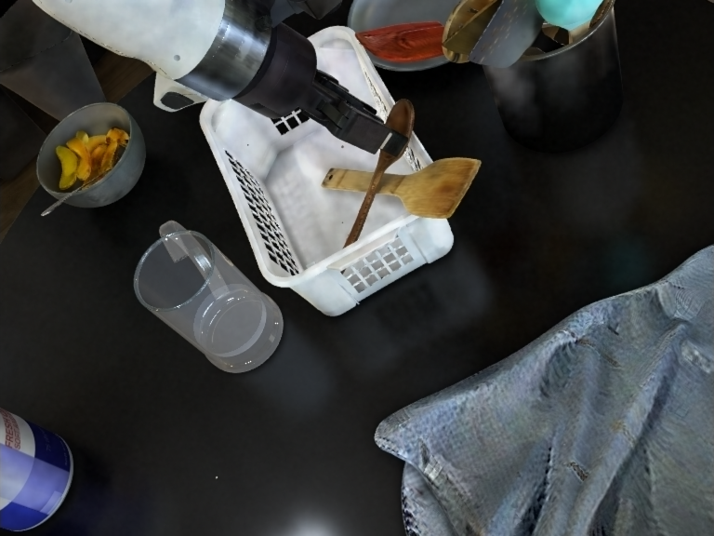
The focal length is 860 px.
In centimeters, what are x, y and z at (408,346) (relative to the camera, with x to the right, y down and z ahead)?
(5.1, 7.8, 85.4)

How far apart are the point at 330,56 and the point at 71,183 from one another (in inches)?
14.91

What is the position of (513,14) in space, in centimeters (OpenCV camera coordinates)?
(12.5, -20.2, 68.2)

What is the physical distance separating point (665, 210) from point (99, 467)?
2.095 ft

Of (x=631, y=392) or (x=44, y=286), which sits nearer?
(x=631, y=392)

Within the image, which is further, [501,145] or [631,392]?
[501,145]

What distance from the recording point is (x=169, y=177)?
1083 mm

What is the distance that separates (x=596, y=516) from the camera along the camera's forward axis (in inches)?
27.46

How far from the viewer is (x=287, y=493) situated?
82.5cm

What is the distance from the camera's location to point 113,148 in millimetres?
1093

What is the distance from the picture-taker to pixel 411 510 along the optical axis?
2.525ft

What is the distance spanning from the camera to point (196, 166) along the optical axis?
1.075 m

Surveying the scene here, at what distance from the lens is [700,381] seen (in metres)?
0.728

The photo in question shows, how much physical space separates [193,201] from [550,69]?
47.2cm

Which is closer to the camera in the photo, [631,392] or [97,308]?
[631,392]

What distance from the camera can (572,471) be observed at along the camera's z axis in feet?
2.364

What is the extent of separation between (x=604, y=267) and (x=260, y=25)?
398 millimetres
